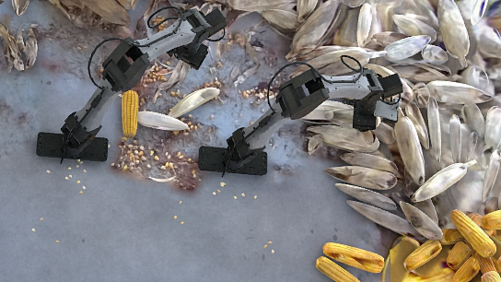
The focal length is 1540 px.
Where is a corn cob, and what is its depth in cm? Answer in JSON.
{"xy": [364, 257], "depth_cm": 434.4}
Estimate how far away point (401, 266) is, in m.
4.405
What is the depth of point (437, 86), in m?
4.620
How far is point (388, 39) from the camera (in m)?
4.661
